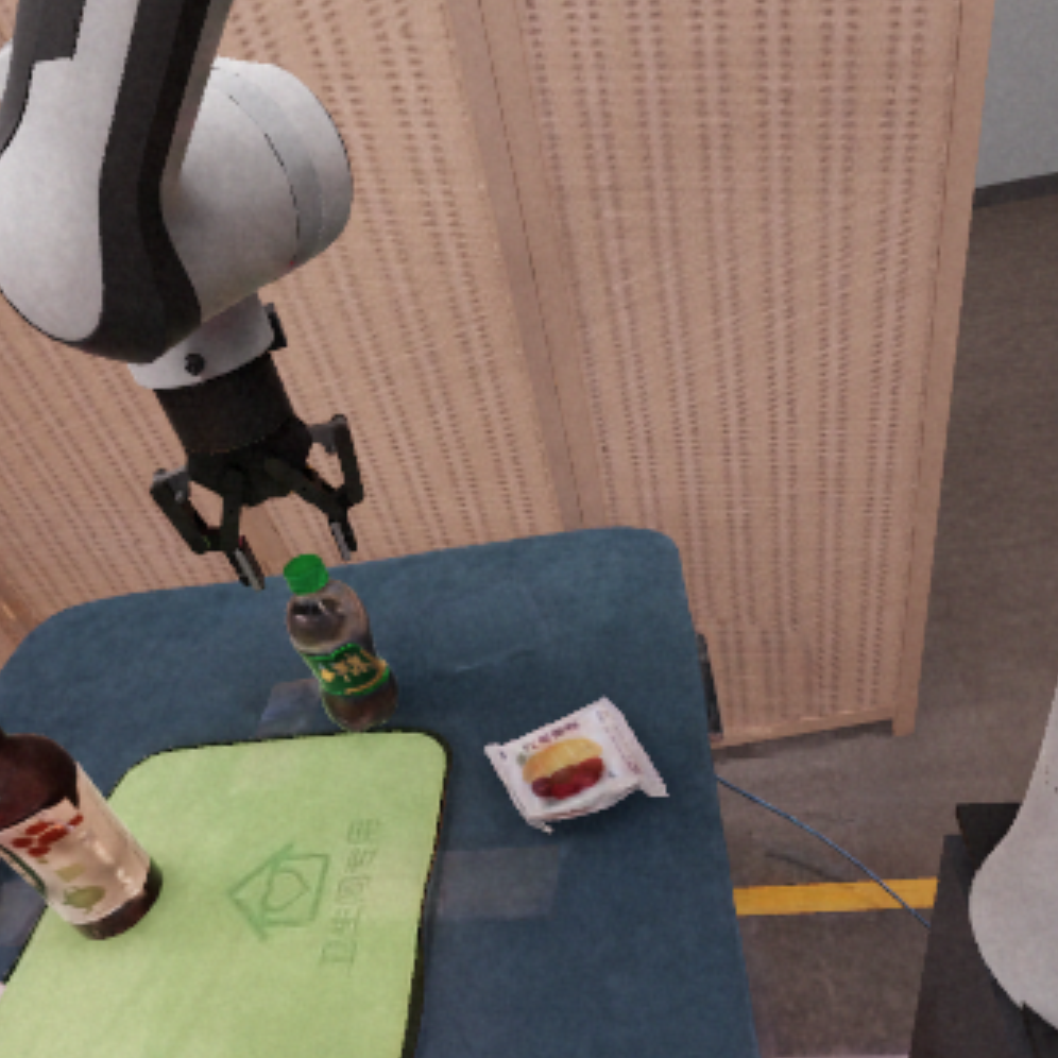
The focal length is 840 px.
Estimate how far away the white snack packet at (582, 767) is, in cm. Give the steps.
Real span ≈ 9.9 cm
Opposite edges: (513, 796), (640, 745)
Span in the image = √((640 - 513)² + (796 - 745)²) = 137 px
Depth = focal length × real span / span in the image = 840 × 9.9 / 137 = 60.7 cm
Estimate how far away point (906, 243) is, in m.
0.966
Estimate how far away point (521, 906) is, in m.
0.547
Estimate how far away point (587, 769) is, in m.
0.589
